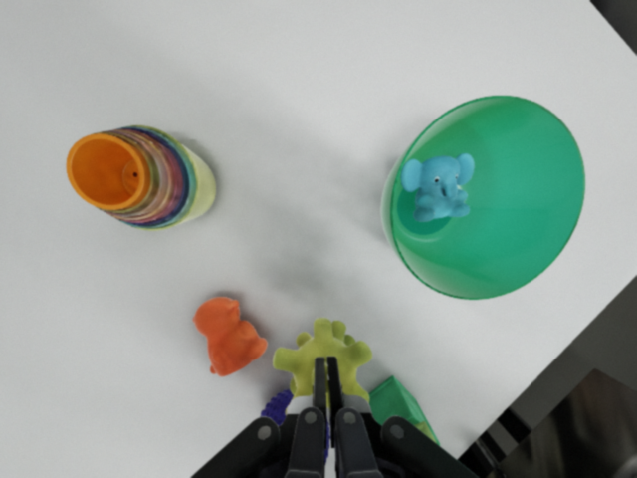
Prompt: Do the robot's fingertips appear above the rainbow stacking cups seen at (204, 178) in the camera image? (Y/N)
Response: N.

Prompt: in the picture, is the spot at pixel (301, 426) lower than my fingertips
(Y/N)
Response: Y.

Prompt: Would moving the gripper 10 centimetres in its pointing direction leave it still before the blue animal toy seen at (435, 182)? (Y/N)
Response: N.

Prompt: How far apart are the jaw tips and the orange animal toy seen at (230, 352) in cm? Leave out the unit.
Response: 12.3

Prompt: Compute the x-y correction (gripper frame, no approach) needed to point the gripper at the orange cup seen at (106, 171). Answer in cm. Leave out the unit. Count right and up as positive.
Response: -16.8, +13.6

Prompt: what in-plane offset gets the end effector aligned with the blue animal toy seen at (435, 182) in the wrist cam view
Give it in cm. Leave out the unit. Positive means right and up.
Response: +10.9, +13.6

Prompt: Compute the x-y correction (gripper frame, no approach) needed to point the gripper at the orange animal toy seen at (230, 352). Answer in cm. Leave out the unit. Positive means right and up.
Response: -9.5, -3.4

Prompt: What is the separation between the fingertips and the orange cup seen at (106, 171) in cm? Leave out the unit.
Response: 21.9

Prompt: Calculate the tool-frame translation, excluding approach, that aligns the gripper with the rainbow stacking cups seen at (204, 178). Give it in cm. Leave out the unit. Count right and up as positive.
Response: -11.1, +13.8

